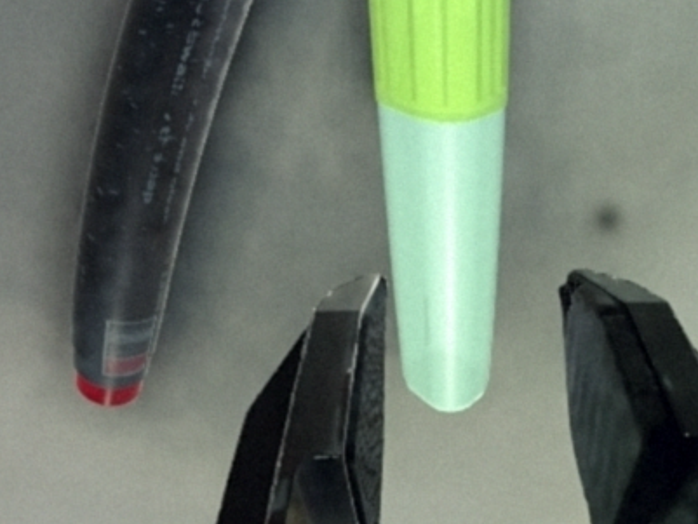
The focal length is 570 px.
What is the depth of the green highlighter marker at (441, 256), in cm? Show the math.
Real span: about 2.2 cm
Opposite edges: (392, 256), (497, 256)
Span in the image = 497 - 392 = 105 px
Distance = focal length * real span / span in the image = 570 * 2.2 / 105 = 11.9 cm
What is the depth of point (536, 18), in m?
0.11
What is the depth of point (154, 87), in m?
0.07
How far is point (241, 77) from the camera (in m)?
0.09
